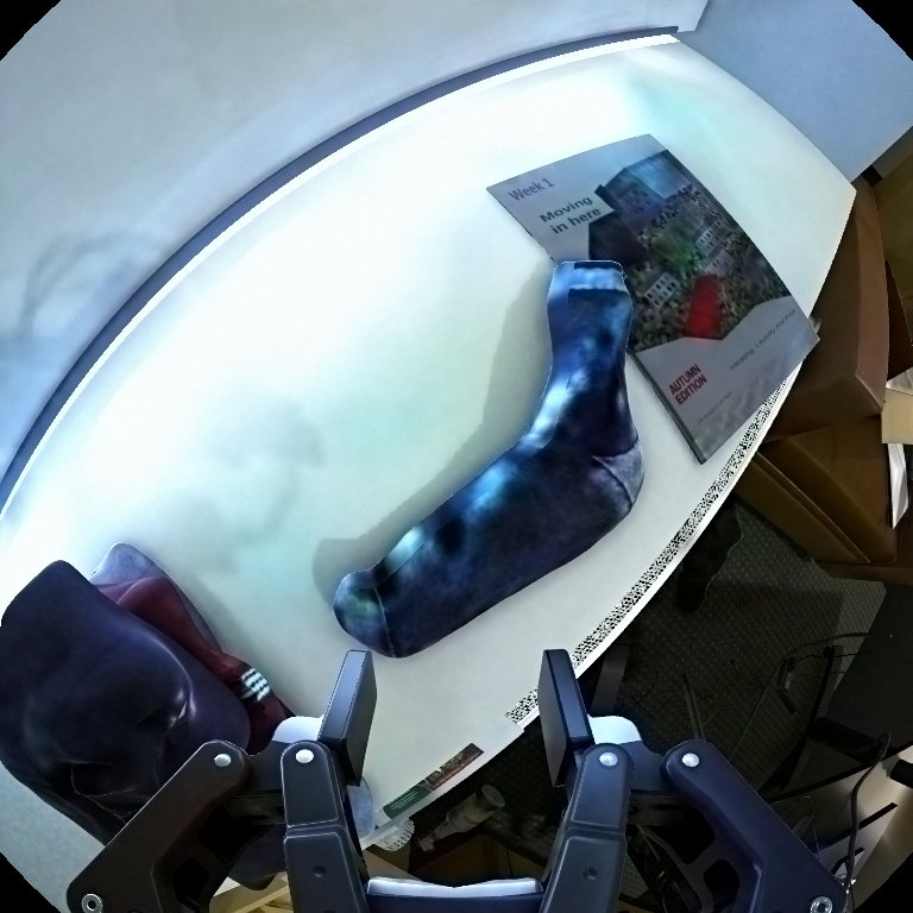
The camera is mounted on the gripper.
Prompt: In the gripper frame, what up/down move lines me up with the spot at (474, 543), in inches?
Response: down by 0.5

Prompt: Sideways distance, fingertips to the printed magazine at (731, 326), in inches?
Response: right by 9.1

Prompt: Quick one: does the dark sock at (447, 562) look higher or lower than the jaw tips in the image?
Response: higher

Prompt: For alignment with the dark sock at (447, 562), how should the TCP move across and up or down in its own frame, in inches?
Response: left by 0.2, down by 0.9

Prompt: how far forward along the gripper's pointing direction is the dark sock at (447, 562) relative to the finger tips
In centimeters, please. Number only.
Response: 11.6

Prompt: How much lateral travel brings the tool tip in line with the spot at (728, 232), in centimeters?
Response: right by 26.1

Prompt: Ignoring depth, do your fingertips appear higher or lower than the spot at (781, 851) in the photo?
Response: higher

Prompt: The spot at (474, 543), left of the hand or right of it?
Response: right

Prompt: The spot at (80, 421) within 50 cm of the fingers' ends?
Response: yes

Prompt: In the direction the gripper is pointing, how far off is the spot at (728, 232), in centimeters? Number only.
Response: 24.3

